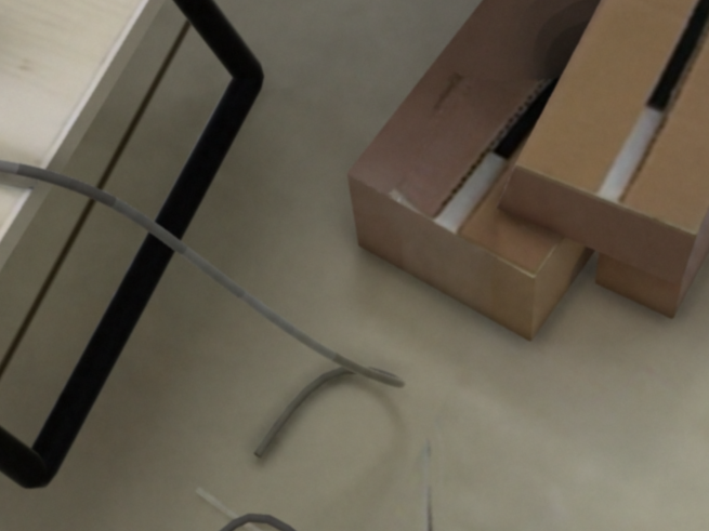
Operator: I want to know how far the grey glue gun cord near x=15, y=167 is from the camera. Report lengths in millimetres.
Robot: 573 mm
Operator: Taking 900 mm as the threshold, is the spot at x=117, y=5 beyond it from the camera? (yes/no)
Robot: no
Operator: What's the depth of the spot at x=142, y=279 in this frame in millimetres?
Robot: 806 mm
Operator: Range to the spot at x=567, y=157 in millimetres?
Robot: 675 mm
Operator: How far is the spot at x=416, y=200 from where the picture was taken in millimetres?
Robot: 743 mm
